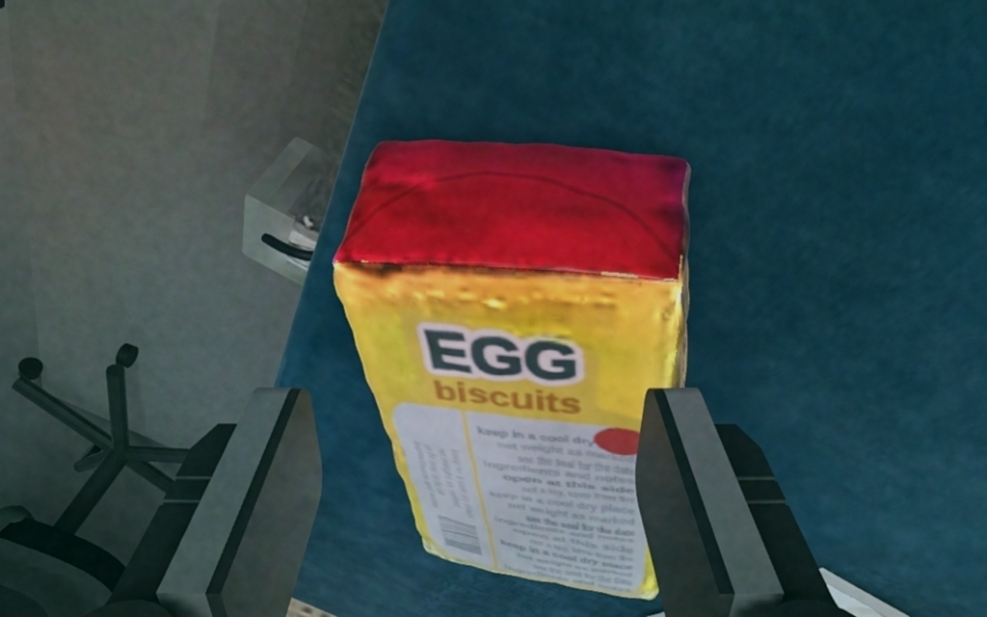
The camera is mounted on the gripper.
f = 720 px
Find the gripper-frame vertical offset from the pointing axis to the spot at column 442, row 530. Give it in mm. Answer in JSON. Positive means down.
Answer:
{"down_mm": 154}
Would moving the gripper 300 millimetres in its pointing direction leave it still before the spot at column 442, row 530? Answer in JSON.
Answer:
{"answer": false}
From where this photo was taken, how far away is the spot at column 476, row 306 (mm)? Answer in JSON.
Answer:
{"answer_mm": 198}
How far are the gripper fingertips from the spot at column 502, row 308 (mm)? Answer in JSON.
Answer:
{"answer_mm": 91}
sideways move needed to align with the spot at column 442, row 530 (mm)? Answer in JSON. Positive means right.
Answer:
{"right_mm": -18}
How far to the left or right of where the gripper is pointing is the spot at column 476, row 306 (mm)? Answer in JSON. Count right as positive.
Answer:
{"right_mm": -2}
